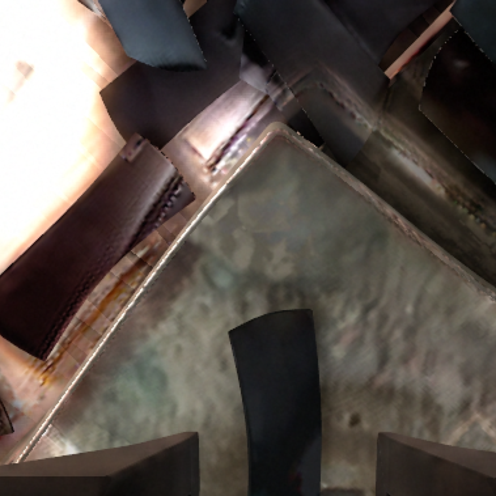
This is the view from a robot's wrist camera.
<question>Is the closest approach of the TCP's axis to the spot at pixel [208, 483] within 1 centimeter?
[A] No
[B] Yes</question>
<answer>A</answer>
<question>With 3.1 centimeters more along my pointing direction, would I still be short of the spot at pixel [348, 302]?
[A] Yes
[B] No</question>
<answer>B</answer>
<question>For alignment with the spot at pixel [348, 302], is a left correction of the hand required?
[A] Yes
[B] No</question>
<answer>B</answer>
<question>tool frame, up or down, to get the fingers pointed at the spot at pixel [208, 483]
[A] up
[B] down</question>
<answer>B</answer>
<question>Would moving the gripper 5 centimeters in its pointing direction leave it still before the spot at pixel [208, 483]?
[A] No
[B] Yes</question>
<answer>A</answer>
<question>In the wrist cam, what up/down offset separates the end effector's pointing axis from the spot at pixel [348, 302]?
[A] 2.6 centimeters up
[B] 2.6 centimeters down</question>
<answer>A</answer>
